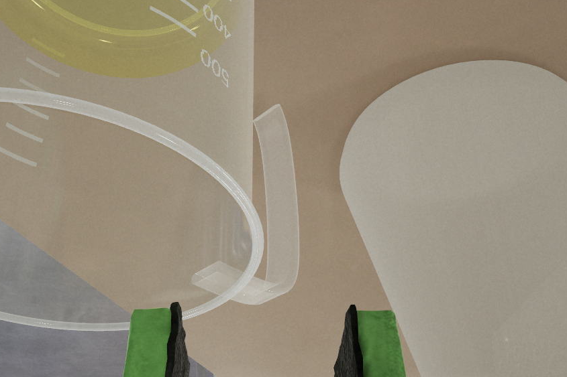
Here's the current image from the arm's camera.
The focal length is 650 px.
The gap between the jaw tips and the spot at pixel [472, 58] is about 166 millimetres.
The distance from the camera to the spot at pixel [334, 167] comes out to 297 millimetres.
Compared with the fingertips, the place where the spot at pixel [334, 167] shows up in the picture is higher.
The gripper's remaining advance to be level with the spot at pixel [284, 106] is 147 millimetres.
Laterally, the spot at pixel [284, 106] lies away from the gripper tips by 13 millimetres right.
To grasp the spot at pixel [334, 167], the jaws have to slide right.
